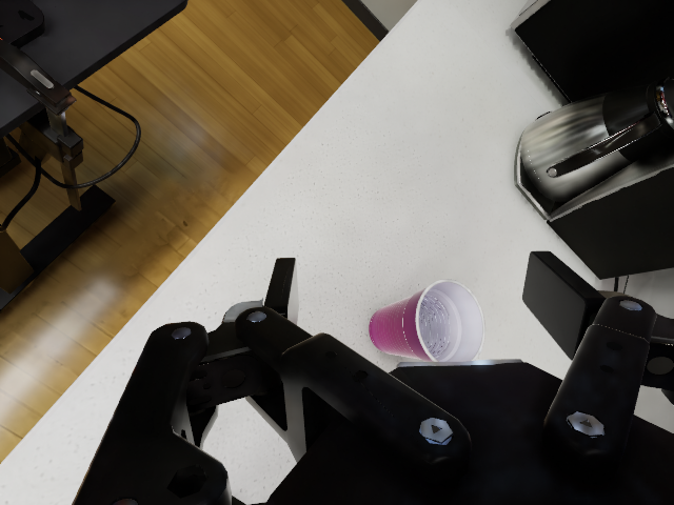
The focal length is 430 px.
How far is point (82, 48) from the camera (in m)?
0.40
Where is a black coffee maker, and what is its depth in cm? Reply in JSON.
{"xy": [613, 240], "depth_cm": 68.0}
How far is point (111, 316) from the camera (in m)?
1.16
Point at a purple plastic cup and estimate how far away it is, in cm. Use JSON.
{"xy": [433, 316], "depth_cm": 50.9}
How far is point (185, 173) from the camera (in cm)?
134.1
